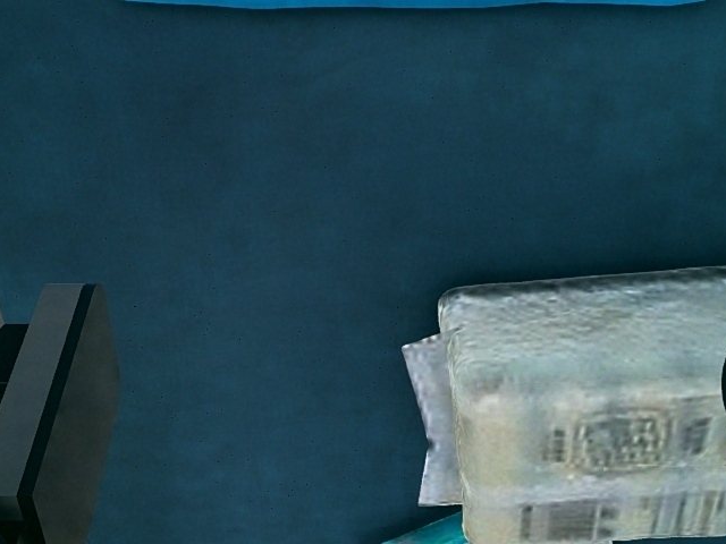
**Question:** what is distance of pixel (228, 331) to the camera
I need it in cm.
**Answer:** about 47.3 centimetres

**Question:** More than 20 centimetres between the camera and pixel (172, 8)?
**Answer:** yes

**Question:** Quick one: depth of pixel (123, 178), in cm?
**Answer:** about 41.7 centimetres

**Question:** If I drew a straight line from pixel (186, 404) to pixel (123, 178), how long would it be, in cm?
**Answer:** about 13.6 centimetres

